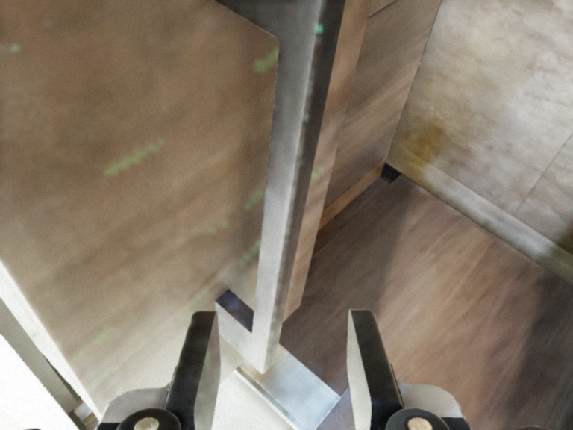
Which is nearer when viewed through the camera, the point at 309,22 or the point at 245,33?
the point at 309,22

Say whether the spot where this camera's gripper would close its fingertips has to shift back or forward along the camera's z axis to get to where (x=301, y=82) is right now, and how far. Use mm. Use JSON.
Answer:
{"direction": "back", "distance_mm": 25}

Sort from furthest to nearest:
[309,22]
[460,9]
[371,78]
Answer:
1. [460,9]
2. [371,78]
3. [309,22]

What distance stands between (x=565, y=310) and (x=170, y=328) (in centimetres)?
89.0

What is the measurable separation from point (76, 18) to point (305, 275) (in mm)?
254

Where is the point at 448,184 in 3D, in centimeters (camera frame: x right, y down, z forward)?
(34.6, -6.4, 107.9)

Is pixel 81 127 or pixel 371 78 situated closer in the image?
pixel 81 127

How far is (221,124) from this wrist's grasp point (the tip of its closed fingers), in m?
0.068

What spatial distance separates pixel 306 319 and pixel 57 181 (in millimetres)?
751

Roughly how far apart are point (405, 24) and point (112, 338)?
669 mm

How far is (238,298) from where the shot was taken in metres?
0.240

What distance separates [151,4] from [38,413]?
1.892 ft

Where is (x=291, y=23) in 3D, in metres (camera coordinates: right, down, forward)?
(0.001, -0.040, 0.106)

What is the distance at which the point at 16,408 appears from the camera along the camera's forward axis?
51.9 cm

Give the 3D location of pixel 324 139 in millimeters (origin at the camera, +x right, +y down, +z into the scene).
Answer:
(17, -34, 227)

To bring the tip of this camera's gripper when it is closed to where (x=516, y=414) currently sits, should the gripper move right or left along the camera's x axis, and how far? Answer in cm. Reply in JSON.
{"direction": "right", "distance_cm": 35.5}

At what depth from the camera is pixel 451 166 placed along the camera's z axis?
1.046 meters

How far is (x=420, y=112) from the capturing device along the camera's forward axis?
1.023 metres

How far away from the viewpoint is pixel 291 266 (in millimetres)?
183

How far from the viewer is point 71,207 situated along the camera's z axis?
0.421 feet

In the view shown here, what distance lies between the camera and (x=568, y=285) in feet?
3.097

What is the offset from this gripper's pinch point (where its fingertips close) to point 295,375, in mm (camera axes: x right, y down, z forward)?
(7, 80, 223)

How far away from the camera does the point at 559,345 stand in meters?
0.863

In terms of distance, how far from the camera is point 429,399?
104 millimetres

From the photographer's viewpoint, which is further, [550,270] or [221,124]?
[550,270]

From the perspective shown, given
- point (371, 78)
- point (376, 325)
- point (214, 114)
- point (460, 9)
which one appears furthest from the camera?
point (460, 9)

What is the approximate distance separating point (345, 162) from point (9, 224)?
780 mm
